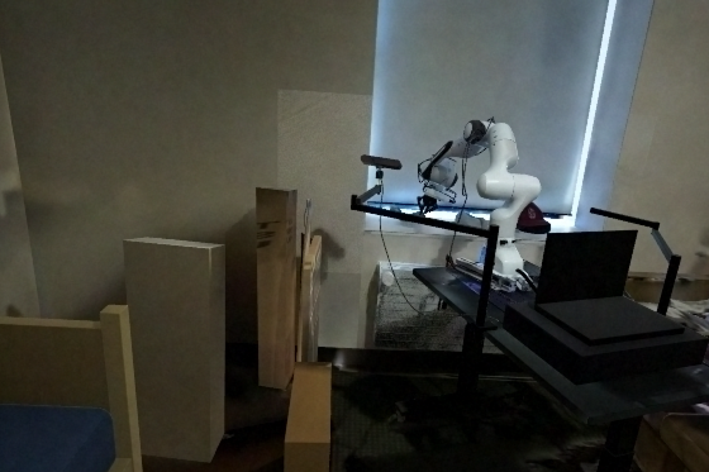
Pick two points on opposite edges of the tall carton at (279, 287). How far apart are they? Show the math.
Actual size ≈ 19.8 cm
Edge pixels: (257, 287), (296, 287)
Size in the image = 296 - 257 = 39 px
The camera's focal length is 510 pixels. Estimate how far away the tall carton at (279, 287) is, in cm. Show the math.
Distance from the camera = focal length · actual size / size in the image = 510 · 19.8 / 39 = 258.9 cm
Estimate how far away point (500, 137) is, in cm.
206.7
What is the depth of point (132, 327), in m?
1.869
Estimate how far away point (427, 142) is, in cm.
284.5
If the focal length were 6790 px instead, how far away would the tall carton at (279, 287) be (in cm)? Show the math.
Distance from the camera = focal length · actual size / size in the image = 6790 · 19.8 / 39 = 3447.2 cm
